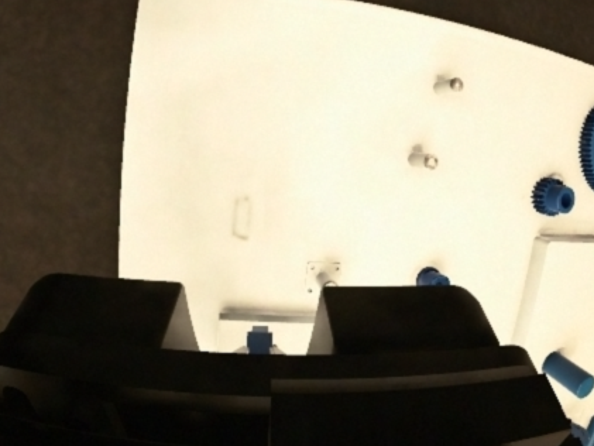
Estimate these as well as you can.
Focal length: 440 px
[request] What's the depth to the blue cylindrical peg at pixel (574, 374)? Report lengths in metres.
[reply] 0.218 m
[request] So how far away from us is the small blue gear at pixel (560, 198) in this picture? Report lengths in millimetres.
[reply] 214 mm
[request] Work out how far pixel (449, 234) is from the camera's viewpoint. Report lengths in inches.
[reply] 9.0 in
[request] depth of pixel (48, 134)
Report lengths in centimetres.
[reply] 18.8 cm
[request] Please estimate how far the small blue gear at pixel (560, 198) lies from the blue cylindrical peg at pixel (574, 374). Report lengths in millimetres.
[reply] 107 mm
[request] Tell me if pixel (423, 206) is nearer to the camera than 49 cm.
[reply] yes
